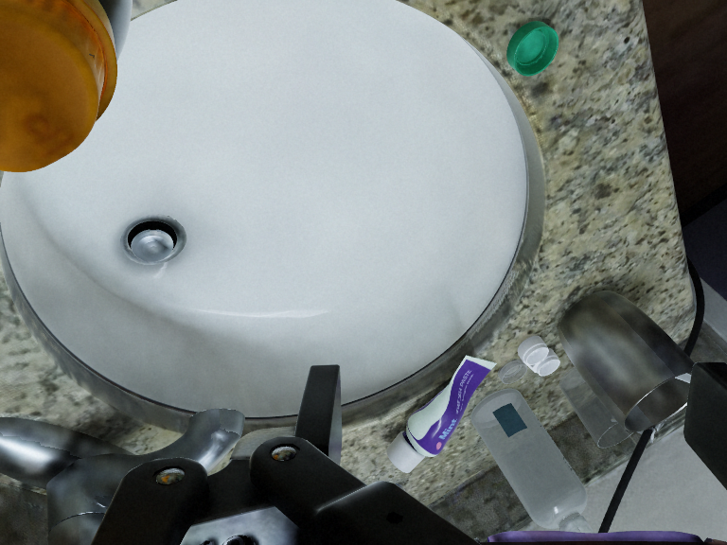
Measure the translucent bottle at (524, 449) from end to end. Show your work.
True size ≈ 13.6 cm
Endpoints: (490, 394), (568, 520)
Apparent size = sqrt((568 - 490)^2 + (520 - 394)^2) = 148 px
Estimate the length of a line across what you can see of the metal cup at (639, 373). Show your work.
True size ≈ 13.1 cm
Endpoints: (579, 300), (674, 414)
Apparent size = sqrt((674 - 579)^2 + (414 - 300)^2) = 148 px
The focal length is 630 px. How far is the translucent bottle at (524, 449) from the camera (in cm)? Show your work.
Depth = focal length * true size / apparent size = 630 * 13.6 / 148 = 57.9 cm
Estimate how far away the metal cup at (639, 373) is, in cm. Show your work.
Depth = focal length * true size / apparent size = 630 * 13.1 / 148 = 55.8 cm
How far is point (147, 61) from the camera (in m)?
0.432
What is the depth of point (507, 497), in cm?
73.5
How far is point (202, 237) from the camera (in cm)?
58.1
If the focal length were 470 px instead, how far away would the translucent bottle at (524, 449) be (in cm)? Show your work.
Depth = focal length * true size / apparent size = 470 * 13.6 / 148 = 43.2 cm
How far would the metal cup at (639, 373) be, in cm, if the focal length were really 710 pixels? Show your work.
Depth = focal length * true size / apparent size = 710 * 13.1 / 148 = 62.8 cm
